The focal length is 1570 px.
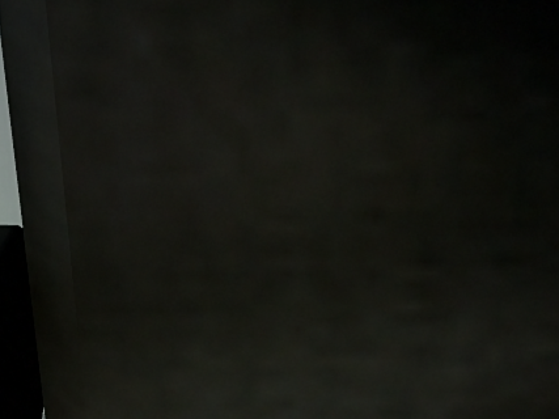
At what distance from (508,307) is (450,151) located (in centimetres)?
1.1

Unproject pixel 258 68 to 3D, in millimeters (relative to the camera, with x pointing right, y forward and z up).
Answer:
(-1, 80, 7)

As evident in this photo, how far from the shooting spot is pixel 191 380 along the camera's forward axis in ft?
0.300

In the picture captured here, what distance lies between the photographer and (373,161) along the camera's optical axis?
0.083 metres

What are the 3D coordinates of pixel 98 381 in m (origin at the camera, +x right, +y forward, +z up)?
(-0.010, 0.091, -0.010)

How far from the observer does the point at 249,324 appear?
0.292 ft

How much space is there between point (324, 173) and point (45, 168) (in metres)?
0.015

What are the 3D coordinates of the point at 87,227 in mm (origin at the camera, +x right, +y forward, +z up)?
(-10, 85, -1)

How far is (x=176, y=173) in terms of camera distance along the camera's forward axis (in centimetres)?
8.3

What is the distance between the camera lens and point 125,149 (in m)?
0.082

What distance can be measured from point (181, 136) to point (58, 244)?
10 millimetres

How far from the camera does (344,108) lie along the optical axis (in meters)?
0.081

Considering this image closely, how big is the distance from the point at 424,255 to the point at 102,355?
1.9 centimetres

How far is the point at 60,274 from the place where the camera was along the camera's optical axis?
0.288ft

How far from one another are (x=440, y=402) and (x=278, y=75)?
24 mm

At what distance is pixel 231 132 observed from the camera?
0.082 metres

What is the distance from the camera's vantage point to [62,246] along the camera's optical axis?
3.40 inches
